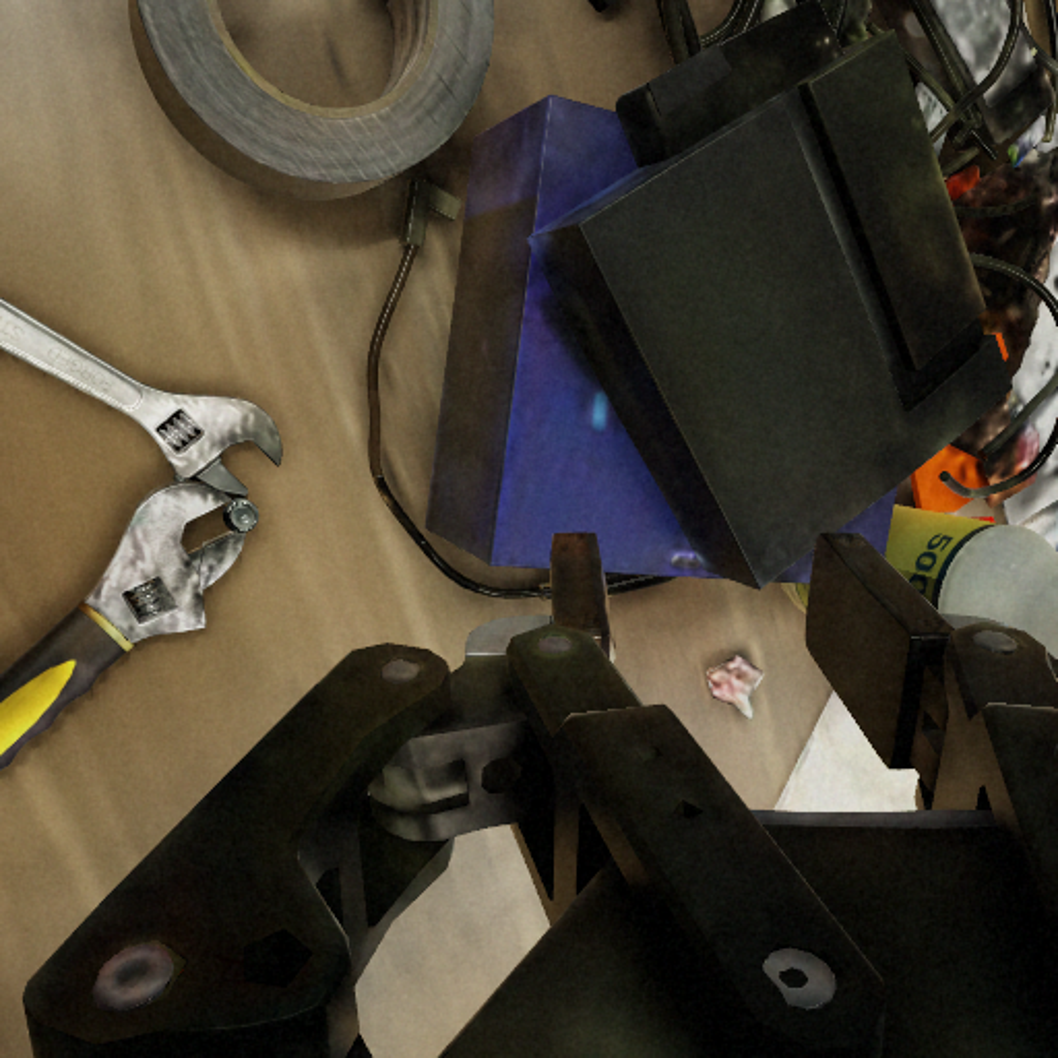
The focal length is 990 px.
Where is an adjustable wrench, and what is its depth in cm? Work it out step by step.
Pixel: (182, 583)
Edges: (34, 737), (227, 495)
Size in pixels = sqrt((227 - 34)^2 + (737 - 495)^2) = 310 px
Actual size ≈ 11.9 cm
Distance from the camera = focal length * actual size / size in pixels = 990 * 11.9 / 310 = 38.0 cm
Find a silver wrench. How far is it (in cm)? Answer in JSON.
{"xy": [220, 418], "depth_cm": 39.9}
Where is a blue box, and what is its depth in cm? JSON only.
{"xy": [509, 496], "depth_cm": 37.5}
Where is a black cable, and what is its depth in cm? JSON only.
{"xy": [416, 218], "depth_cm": 41.6}
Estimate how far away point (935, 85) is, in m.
0.485
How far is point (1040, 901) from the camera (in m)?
0.078
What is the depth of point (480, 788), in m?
0.119
